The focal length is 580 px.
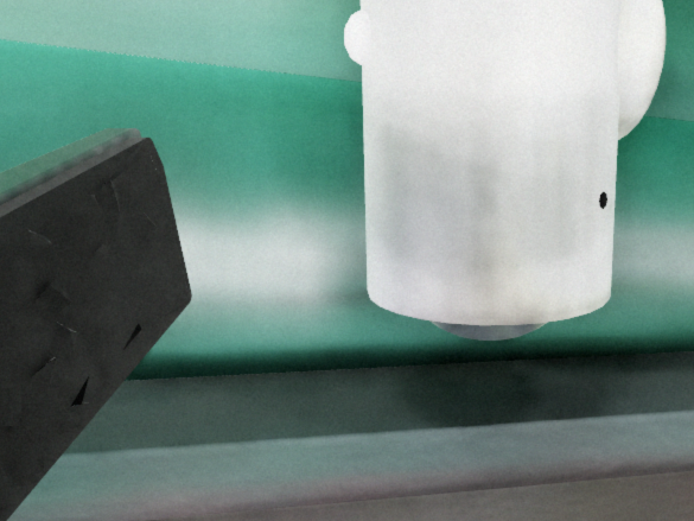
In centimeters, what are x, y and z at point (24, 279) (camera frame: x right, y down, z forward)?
(-2.7, 0.2, 6.0)

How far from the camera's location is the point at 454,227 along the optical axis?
98mm

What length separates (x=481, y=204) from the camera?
0.313 ft

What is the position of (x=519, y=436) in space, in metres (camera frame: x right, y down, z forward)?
(0.038, 0.037, 0.119)

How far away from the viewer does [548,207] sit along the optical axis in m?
0.095

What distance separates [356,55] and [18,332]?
7.4 cm

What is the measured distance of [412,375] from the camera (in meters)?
0.148

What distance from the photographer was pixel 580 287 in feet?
0.328

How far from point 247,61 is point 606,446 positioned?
12.1 cm

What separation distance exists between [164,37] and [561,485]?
0.491 feet

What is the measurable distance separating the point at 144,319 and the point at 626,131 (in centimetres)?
9.5

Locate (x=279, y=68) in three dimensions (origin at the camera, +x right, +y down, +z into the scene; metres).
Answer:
(-0.014, -0.046, 0.144)

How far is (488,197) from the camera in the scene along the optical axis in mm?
95

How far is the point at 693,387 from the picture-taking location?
0.127m

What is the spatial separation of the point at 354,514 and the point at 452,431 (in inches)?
1.92

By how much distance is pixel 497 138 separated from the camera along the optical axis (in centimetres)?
9.3

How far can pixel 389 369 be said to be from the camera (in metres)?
0.153
